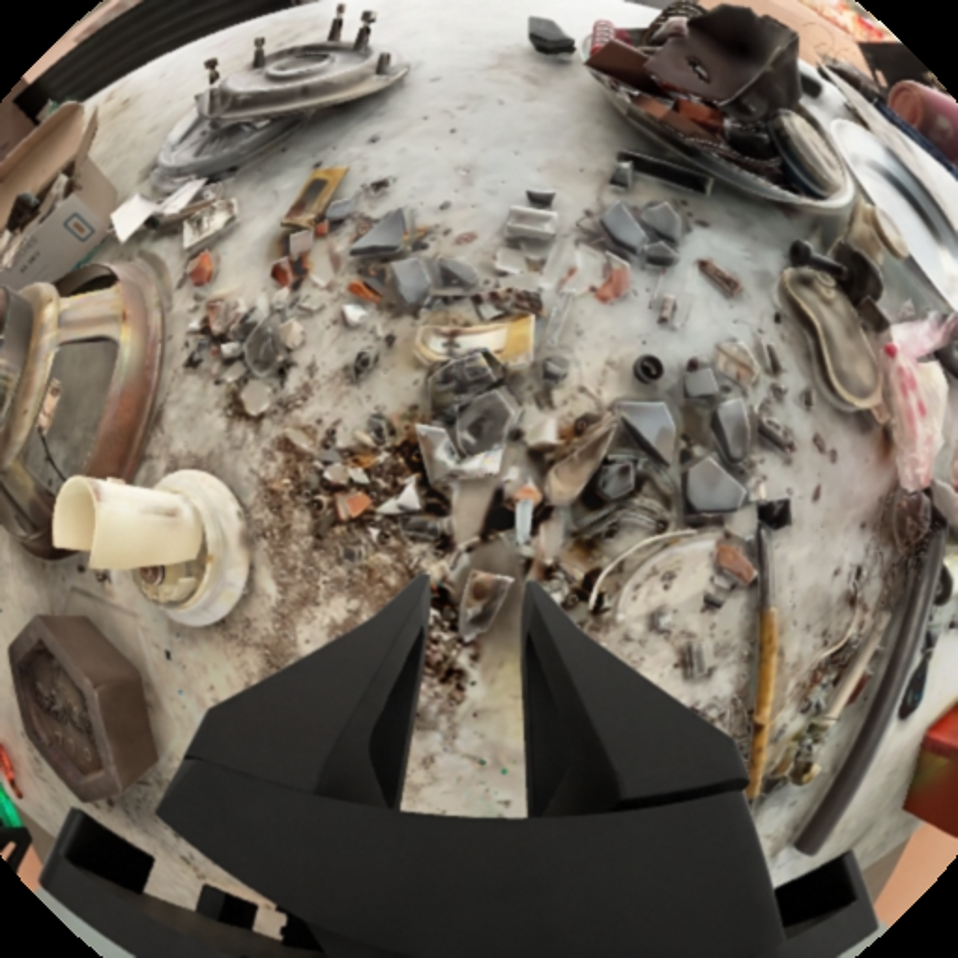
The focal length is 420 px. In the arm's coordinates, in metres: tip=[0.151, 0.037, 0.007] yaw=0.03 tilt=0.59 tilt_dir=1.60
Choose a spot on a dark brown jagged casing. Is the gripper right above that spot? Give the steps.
Dark brown jagged casing: pixel (754, 96)
Where the gripper would land: (477, 577)
Gap right in the image ≈ 0.160 m
Gap up in the image ≈ 0.288 m
Image right, in the arm's axes = (cos(yaw), sin(yaw)) = (cos(0.03), sin(0.03)) = (1.000, 0.030)
Image up, in the arm's axes = (-sin(yaw), cos(yaw)) = (-0.030, 1.000)
Move = gap right * image right + gap up * image up = 0.160 * (1.000, 0.030) + 0.288 * (-0.030, 1.000) = (0.151, 0.293) m
New position = tip + move = (0.151, 0.037) + (0.151, 0.293) = (0.302, 0.330) m
Distance to move = sqrt(0.151^2 + 0.293^2) = 0.330 m
Lined up (within 0.02 m)? 0.330 >= 0.02, so no
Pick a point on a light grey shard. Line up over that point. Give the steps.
Light grey shard: pixel (646, 416)
Where the gripper would land: (477, 577)
Gap right in the image ≈ 0.069 m
Gap up in the image ≈ 0.070 m
Image right, in the arm's axes = (cos(yaw), sin(yaw)) = (cos(0.03), sin(0.03)) = (1.000, 0.030)
Image up, in the arm's axes = (-sin(yaw), cos(yaw)) = (-0.030, 1.000)
Move = gap right * image right + gap up * image up = 0.069 * (1.000, 0.030) + 0.070 * (-0.030, 1.000) = (0.067, 0.072) m
New position = tip + move = (0.151, 0.037) + (0.067, 0.072) = (0.218, 0.109) m
Distance to move = sqrt(0.067^2 + 0.072^2) = 0.098 m
Lined up before the move (within 0.02 m)? 0.098 >= 0.02, so no
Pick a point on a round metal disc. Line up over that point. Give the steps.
Round metal disc: pixel (268, 94)
Where the gripper would land: (477, 577)
Gap right in the image ≈ -0.157 m
Gap up in the image ≈ 0.284 m
Image right, in the arm's axes = (cos(yaw), sin(yaw)) = (cos(0.03), sin(0.03)) = (1.000, 0.030)
Image up, in the arm's axes = (-sin(yaw), cos(yaw)) = (-0.030, 1.000)
Move = gap right * image right + gap up * image up = -0.157 * (1.000, 0.030) + 0.284 * (-0.030, 1.000) = (-0.166, 0.279) m
New position = tip + move = (0.151, 0.037) + (-0.166, 0.279) = (-0.015, 0.316) m
Distance to move = sqrt((-0.166)^2 + 0.279^2) = 0.325 m
Lined up before the move (within 0.02 m)? 0.325 >= 0.02, so no
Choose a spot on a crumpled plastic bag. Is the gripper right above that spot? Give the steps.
Crumpled plastic bag: pixel (919, 446)
Where the gripper would land: (477, 577)
Gap right in the image ≈ 0.236 m
Gap up in the image ≈ 0.067 m
Image right, in the arm's axes = (cos(yaw), sin(yaw)) = (cos(0.03), sin(0.03)) = (1.000, 0.030)
Image up, in the arm's axes = (-sin(yaw), cos(yaw)) = (-0.030, 1.000)
Move = gap right * image right + gap up * image up = 0.236 * (1.000, 0.030) + 0.067 * (-0.030, 1.000) = (0.234, 0.074) m
New position = tip + move = (0.151, 0.037) + (0.234, 0.074) = (0.385, 0.111) m
Distance to move = sqrt(0.234^2 + 0.074^2) = 0.245 m
Lined up (within 0.02 m)? 0.245 >= 0.02, so no
